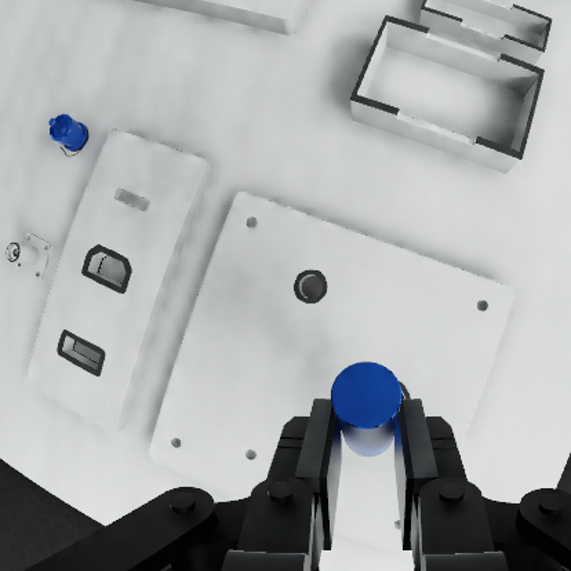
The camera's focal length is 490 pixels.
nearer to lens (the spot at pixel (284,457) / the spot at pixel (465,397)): the spot at pixel (284,457)
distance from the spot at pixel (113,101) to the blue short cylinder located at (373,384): 17.4 cm
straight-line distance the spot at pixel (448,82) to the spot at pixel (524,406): 13.4 cm
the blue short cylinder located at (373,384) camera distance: 10.9 cm
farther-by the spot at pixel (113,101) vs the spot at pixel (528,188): 3.3 cm
